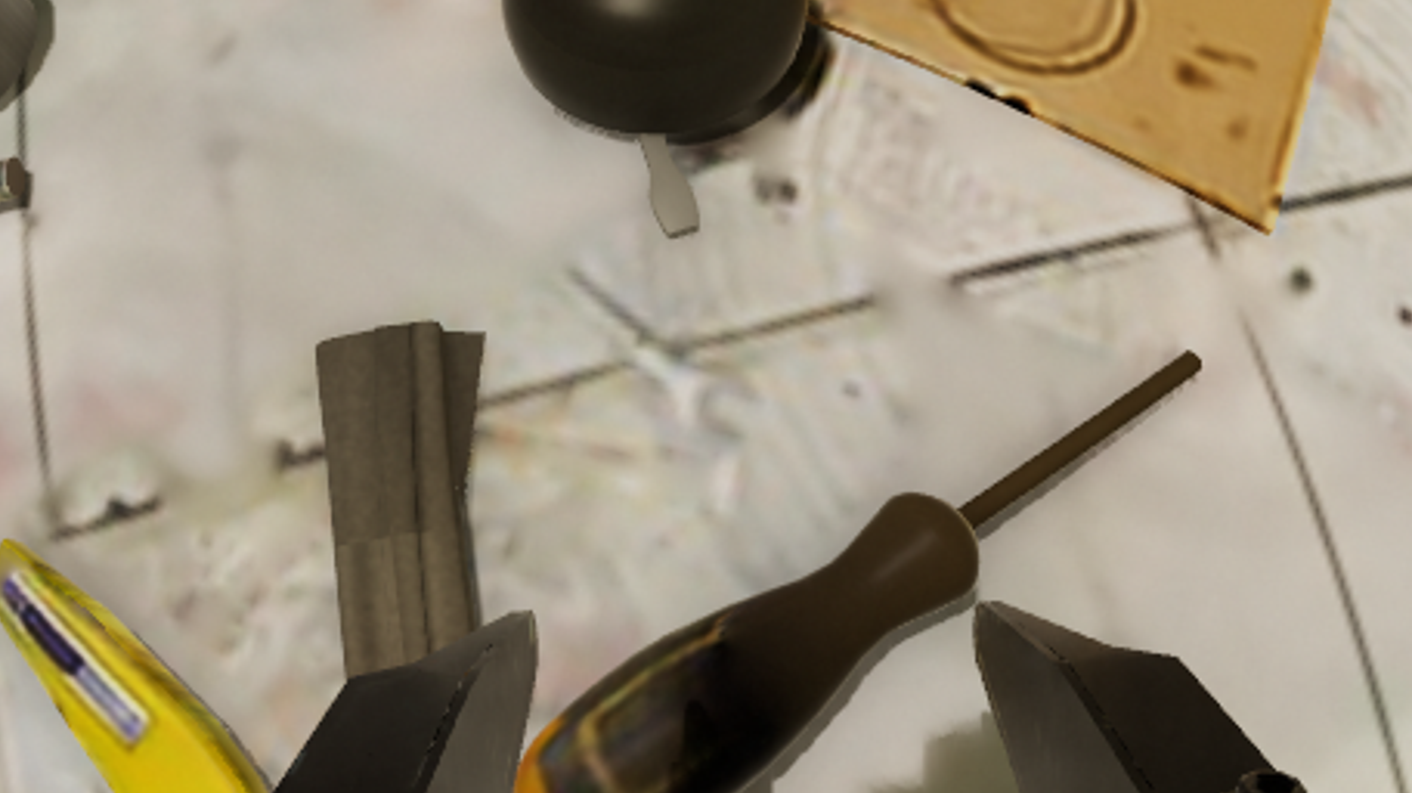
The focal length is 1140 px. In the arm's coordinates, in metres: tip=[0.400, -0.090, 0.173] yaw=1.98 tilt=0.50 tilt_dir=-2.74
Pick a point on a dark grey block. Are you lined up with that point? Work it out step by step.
Dark grey block: pixel (394, 605)
Spot straight below the gripper: (742, 671)
Offset right in the picture: about -0.076 m
Offset up in the picture: about 0.016 m
Picture right, in the arm's axes = (cos(yaw), sin(yaw)) = (cos(1.98), sin(1.98)) = (-0.398, 0.917)
Picture up, in the arm's axes = (-sin(yaw), cos(yaw)) = (-0.917, -0.398)
Move = offset right * picture right + offset up * picture up = -0.076 * (-0.398, 0.917) + 0.016 * (-0.917, -0.398) = (0.016, -0.076) m
Target = tip + move = (0.400, -0.090) + (0.016, -0.076) = (0.416, -0.166) m
Length of the move = sqrt(0.016^2 + (-0.076)^2) = 0.078 m
Lined up (within 0.02 m)? 0.078 >= 0.02, so no
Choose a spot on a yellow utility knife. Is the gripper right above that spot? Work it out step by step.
Yellow utility knife: pixel (94, 670)
Spot straight below the gripper: (742, 671)
Offset right in the picture: about -0.151 m
Offset up in the picture: about 0.001 m
Picture right, in the arm's axes = (cos(yaw), sin(yaw)) = (cos(1.98), sin(1.98)) = (-0.398, 0.917)
Picture up, in the arm's axes = (-sin(yaw), cos(yaw)) = (-0.917, -0.398)
Move = offset right * picture right + offset up * picture up = -0.151 * (-0.398, 0.917) + 0.001 * (-0.917, -0.398) = (0.059, -0.139) m
Target = tip + move = (0.400, -0.090) + (0.059, -0.139) = (0.459, -0.229) m
Length of the move = sqrt(0.059^2 + (-0.139)^2) = 0.151 m
Lined up (within 0.02 m)? 0.151 >= 0.02, so no
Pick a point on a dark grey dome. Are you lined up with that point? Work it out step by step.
Dark grey dome: pixel (608, 13)
Spot straight below the gripper: (742, 671)
Offset right in the picture: about -0.027 m
Offset up in the picture: about 0.149 m
Picture right, in the arm's axes = (cos(yaw), sin(yaw)) = (cos(1.98), sin(1.98)) = (-0.398, 0.917)
Picture up, in the arm's axes = (-sin(yaw), cos(yaw)) = (-0.917, -0.398)
Move = offset right * picture right + offset up * picture up = -0.027 * (-0.398, 0.917) + 0.149 * (-0.917, -0.398) = (-0.126, -0.084) m
Target = tip + move = (0.400, -0.090) + (-0.126, -0.084) = (0.274, -0.174) m
Length of the move = sqrt((-0.126)^2 + (-0.084)^2) = 0.151 m
Lined up (within 0.02 m)? 0.151 >= 0.02, so no
